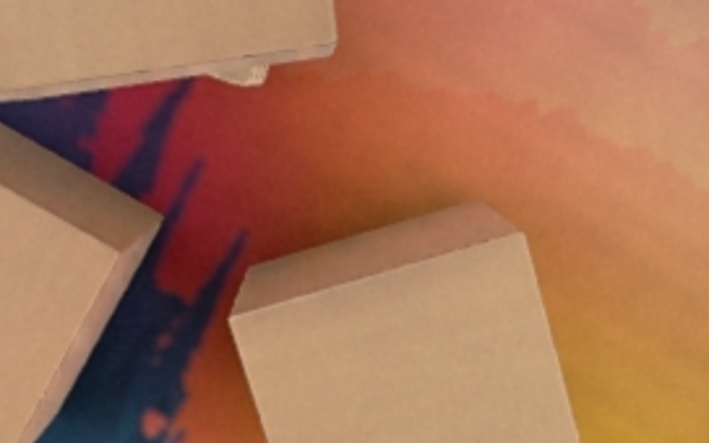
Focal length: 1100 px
Point (x=327, y=350) is at a depth of 214 mm.
The 3D distance between the large wooden block at (x=381, y=410) and point (x=606, y=118) comes to 99 mm.
Comparing how far the large wooden block at (x=381, y=410) and point (x=559, y=115) are from the camera, the farther is point (x=559, y=115).
As the crow flies, point (x=126, y=134) to point (x=118, y=376) is 61 mm.
